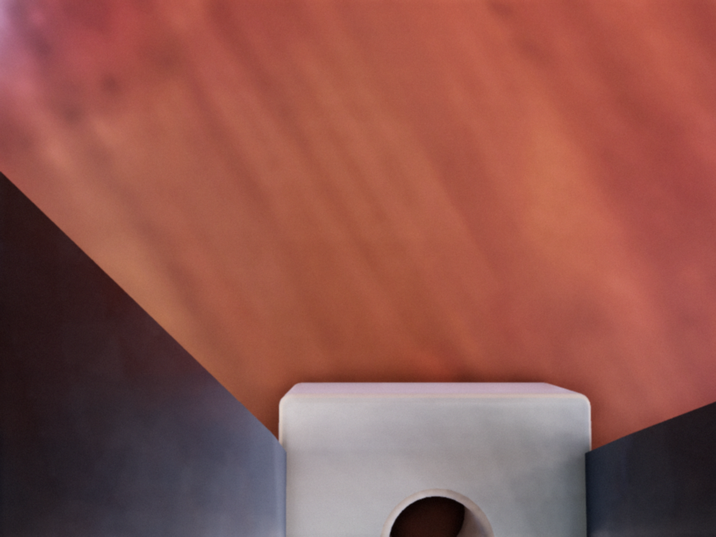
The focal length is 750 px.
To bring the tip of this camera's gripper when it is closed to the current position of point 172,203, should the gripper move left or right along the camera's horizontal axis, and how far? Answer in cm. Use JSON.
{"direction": "left", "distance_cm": 2.9}

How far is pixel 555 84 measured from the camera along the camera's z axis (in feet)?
0.298

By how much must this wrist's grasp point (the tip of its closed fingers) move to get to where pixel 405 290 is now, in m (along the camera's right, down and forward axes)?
(-0.001, -0.022, 0.008)

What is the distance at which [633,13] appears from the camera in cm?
9.2

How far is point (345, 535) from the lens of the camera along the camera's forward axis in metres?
0.072

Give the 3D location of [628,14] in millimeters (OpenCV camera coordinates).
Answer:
(33, -31, 92)

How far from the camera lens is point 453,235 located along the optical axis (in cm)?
9.0

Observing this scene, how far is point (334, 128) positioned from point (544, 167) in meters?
0.026

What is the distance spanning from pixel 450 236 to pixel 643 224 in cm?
2.3

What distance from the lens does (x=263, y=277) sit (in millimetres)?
89

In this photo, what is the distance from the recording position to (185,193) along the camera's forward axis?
0.294ft

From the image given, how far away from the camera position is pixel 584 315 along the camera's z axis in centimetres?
8.9

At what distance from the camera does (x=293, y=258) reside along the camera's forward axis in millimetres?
89

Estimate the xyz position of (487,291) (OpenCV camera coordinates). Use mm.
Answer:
(15, 3, 89)

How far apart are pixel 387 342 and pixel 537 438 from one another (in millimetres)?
22

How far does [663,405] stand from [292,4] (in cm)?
6.5

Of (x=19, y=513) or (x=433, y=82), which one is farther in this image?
(x=433, y=82)

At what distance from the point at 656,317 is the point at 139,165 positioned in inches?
2.51

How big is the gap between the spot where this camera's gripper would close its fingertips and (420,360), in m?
0.016

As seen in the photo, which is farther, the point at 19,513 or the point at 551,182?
the point at 551,182

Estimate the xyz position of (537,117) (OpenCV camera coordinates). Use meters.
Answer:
(0.022, -0.018, 0.091)

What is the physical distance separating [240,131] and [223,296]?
0.78 inches

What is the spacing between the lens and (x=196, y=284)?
89mm
